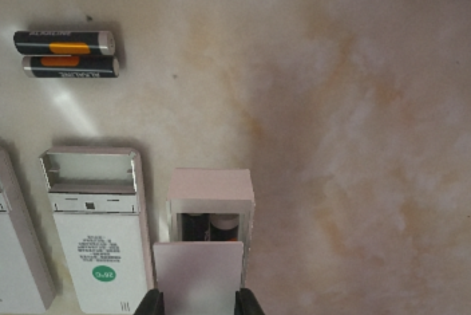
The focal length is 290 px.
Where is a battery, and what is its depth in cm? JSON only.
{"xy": [74, 69], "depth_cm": 13.8}
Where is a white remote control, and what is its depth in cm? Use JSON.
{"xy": [94, 244], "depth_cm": 18.3}
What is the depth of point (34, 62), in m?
0.137
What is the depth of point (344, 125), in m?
0.164
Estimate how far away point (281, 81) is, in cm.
15.2
